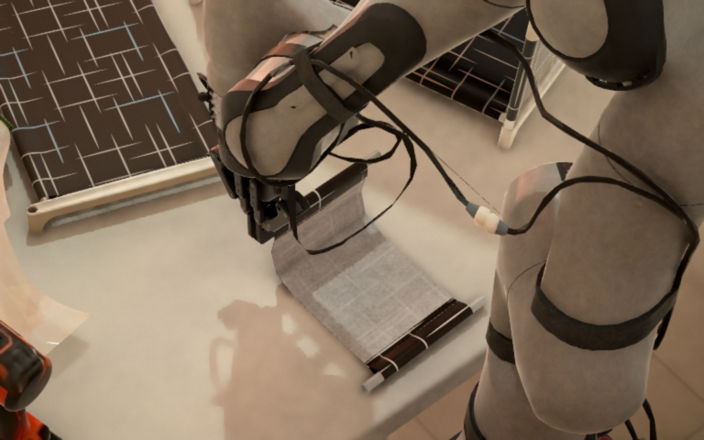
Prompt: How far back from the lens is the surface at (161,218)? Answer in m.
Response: 1.86 m.

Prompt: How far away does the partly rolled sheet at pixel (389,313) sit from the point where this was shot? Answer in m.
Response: 1.80 m.

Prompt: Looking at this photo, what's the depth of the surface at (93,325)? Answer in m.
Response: 1.76 m.

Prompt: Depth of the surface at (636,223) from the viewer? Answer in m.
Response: 1.25 m.

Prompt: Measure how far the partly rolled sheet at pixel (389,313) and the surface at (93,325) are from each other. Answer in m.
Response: 0.32 m.

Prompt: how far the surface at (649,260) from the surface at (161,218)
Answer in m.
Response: 0.73 m.

